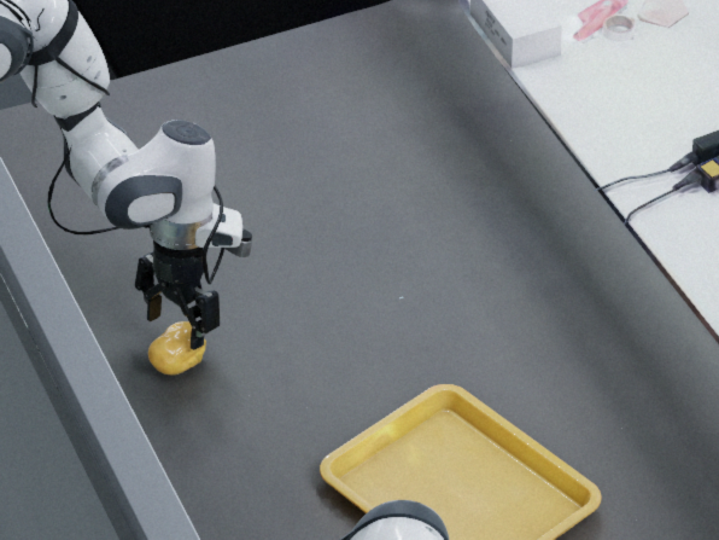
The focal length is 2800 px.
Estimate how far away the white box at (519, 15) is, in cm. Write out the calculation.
Actual span ≈ 11.1 cm
Endpoints: (489, 39), (541, 0)
Span in the image = √((541 - 489)² + (39 - 0)²) = 65 px
Depth = focal length × actual span / span in the image = 2800 × 11.1 / 65 = 478.2 cm
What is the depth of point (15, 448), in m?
2.650
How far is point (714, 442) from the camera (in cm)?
398.9
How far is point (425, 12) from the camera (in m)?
4.830
